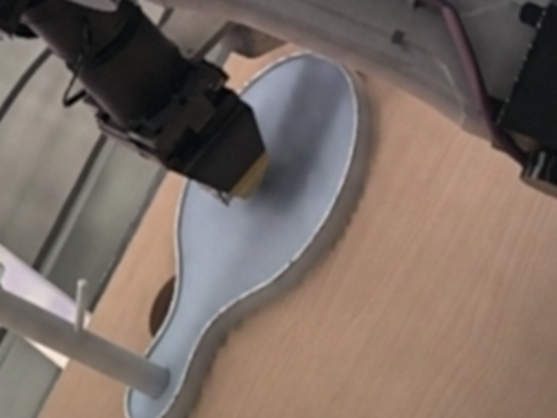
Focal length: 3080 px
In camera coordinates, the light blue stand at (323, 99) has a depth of 1.90 m.
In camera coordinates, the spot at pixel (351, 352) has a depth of 1.79 m.
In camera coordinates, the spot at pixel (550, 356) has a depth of 1.65 m.
